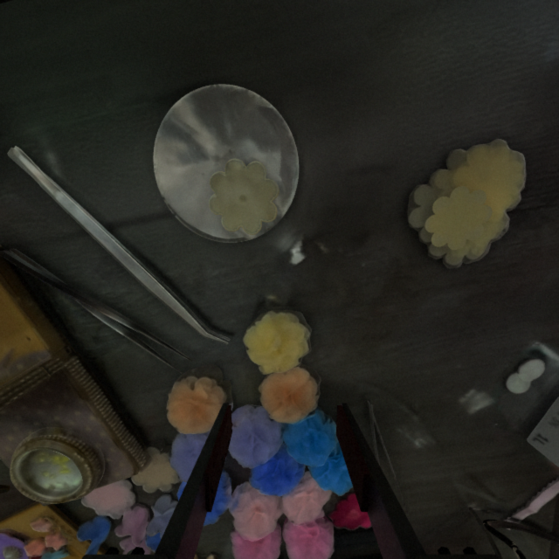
[request] Give me the range from the camera to the curved silver tweezers at (115, 246).
[reply] ~14.4 centimetres.
[request] Is the peach fabric flower at (302, 399) located more distant from the camera compared to the point at (56, 541)?
[reply] No.
[request] am i right that the point at (214, 507) is further from camera than the round grey tray at (196, 117)
[reply] Yes.
